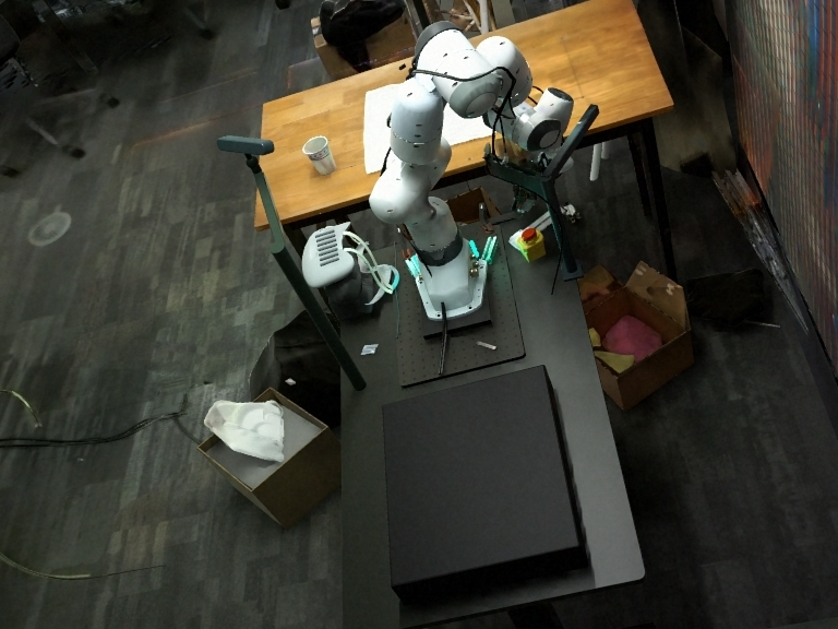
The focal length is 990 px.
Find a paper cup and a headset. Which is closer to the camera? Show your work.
Paper cup: pixel (316, 146), depth ≈ 285.3 cm
Headset: pixel (335, 261), depth ≈ 244.4 cm
Depths: 244.4 < 285.3
Answer: headset
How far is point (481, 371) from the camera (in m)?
2.32
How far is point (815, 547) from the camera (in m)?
2.59
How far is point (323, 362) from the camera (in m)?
3.19
